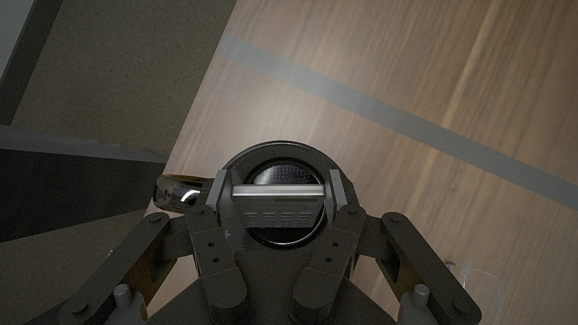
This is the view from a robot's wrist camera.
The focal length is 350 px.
> Estimate how far from the lens the calculator at pixel (294,211) is.
23.0 centimeters
> From where the camera sits, does the spot at (77,225) lie nearer than the spot at (410,212)?
No
> How far off is the spot at (105,115) from whoever took this picture?
119.2 centimeters
> how far between the calculator at pixel (294,211) and the spot at (485,165)
19.6 centimeters
> Along the viewing direction, how far away is the spot at (63,279)?
117.4 centimeters
> What's the range from the camera to the spot at (430,108)?
31.8 centimeters
> How far back from the lens is the spot at (485,165)?
31.6 centimeters
